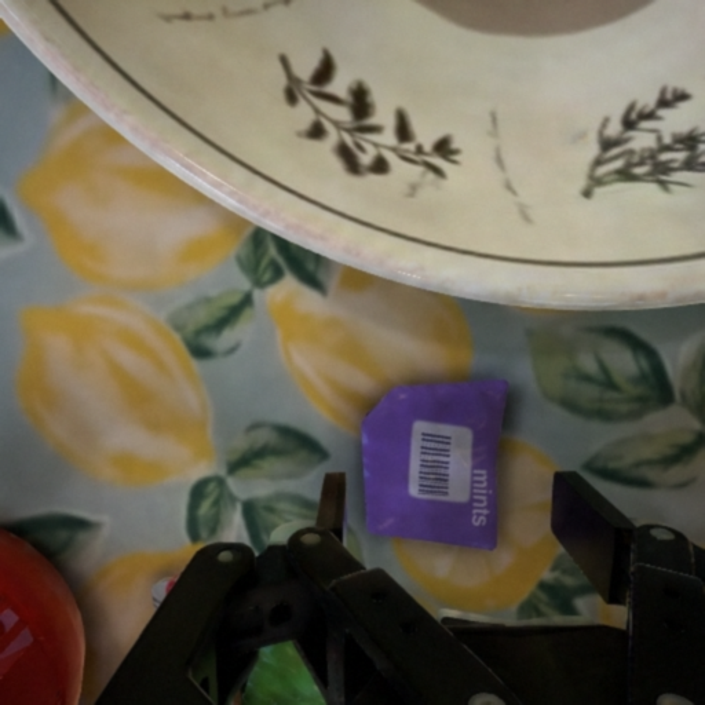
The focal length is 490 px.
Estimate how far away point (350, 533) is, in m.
0.198
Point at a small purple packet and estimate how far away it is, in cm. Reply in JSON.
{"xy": [442, 500], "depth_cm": 18.7}
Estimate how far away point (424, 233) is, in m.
0.116
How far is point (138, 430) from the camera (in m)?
0.190
